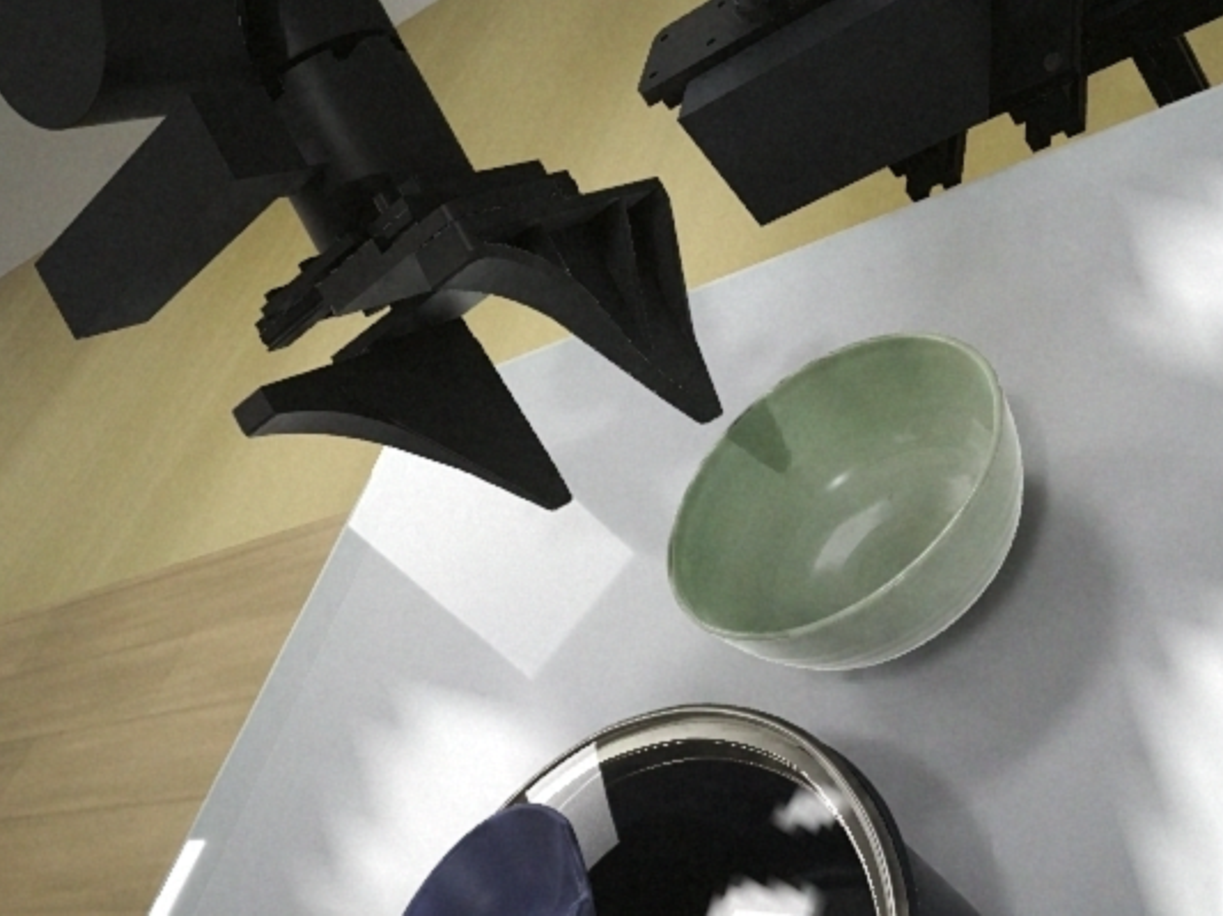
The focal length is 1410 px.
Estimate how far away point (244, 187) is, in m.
0.358
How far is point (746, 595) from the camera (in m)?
0.516
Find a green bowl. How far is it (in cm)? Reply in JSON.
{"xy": [820, 552], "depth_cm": 52.9}
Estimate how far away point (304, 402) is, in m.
0.450
